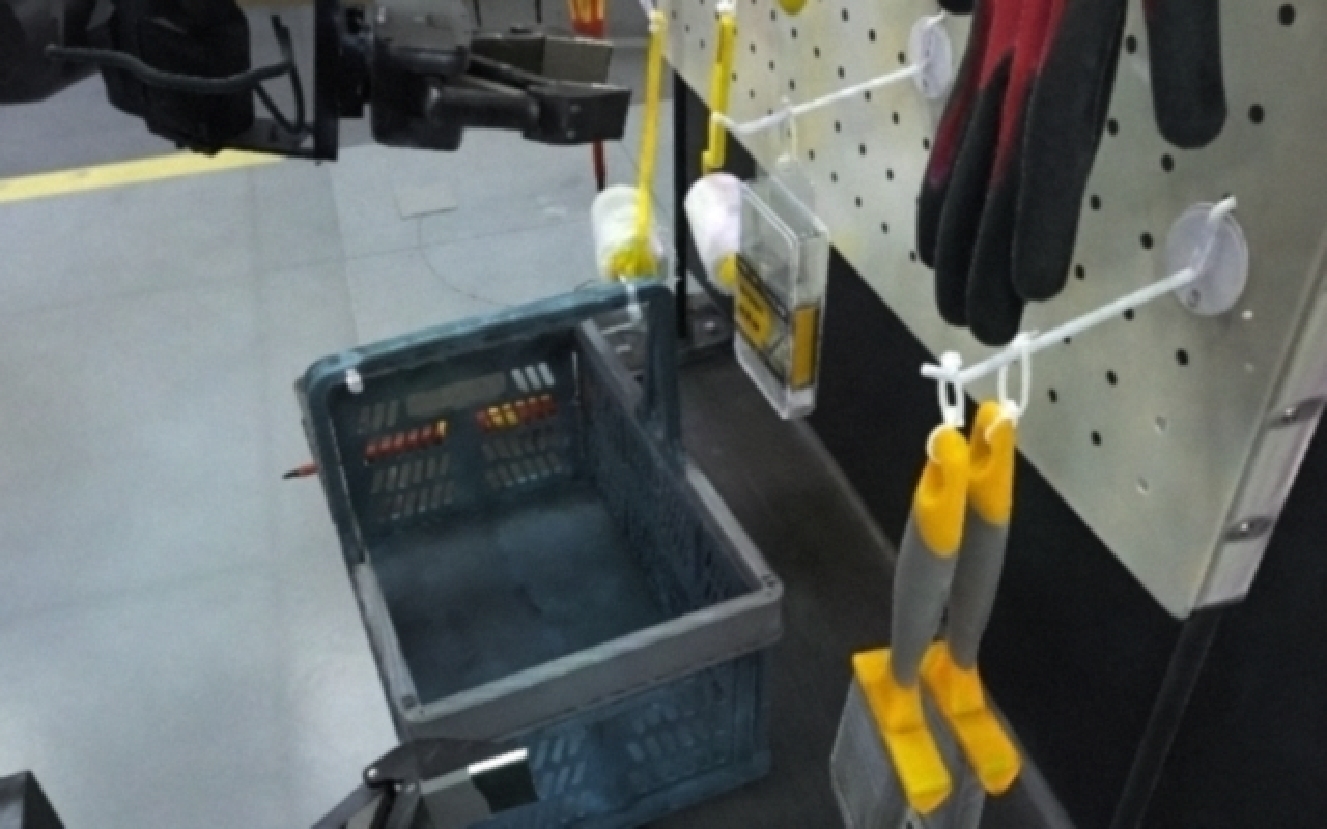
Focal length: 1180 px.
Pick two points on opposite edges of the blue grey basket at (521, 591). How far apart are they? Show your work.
Real span ≈ 20.2 cm
Edges: (364, 626), (733, 514)
Span in pixels = √((733 - 364)² + (626 - 514)²) = 386 px
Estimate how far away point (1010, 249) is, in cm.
29.1
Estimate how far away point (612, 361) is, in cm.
76.5
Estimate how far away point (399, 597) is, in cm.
80.6
